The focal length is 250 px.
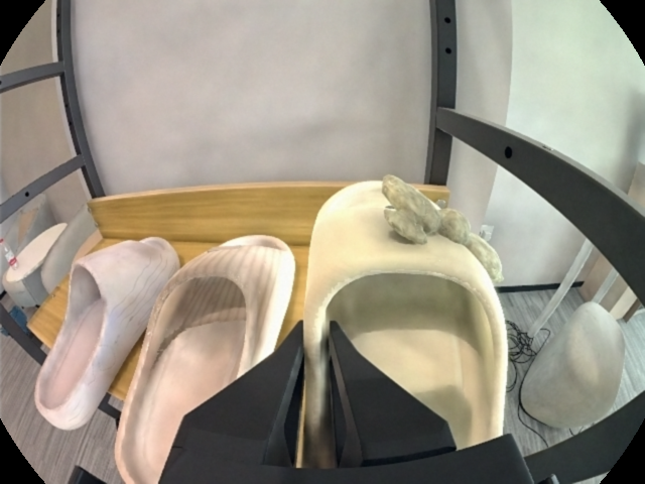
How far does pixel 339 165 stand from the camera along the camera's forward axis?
0.306m

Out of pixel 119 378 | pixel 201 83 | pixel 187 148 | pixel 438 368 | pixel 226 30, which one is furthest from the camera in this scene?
pixel 187 148

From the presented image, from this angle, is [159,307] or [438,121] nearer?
[159,307]

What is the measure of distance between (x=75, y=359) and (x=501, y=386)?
0.323 meters

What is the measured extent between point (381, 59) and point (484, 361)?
287 millimetres

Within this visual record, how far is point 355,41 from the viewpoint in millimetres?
214

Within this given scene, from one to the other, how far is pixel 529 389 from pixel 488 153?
3.757ft

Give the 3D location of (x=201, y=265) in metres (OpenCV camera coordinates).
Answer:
(-0.090, 0.018, 0.174)

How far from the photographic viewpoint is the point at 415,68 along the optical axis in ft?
0.729

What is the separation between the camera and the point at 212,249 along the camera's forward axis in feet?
0.699

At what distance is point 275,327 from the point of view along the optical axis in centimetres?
19.2

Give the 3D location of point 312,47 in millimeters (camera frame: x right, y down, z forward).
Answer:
(-11, -214, 222)

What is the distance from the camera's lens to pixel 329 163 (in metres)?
0.305

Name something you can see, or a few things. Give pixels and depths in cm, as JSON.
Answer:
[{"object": "pouf", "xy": [552, 390], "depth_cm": 52.8}, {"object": "slipper", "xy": [97, 301], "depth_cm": 20.4}, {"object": "desk", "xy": [548, 309], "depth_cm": 85.1}]

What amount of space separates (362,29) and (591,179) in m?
0.261

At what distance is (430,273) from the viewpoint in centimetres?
7.5

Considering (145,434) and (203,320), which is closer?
(145,434)

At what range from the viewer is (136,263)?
0.215 metres
